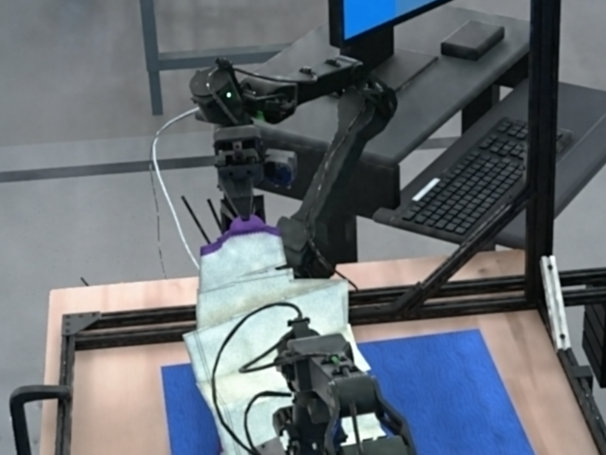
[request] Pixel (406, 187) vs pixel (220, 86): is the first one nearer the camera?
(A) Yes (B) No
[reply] (B) No
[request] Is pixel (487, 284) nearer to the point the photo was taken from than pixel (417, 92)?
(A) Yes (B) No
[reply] (A) Yes
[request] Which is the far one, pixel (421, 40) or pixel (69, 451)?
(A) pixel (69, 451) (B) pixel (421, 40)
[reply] (B) pixel (421, 40)
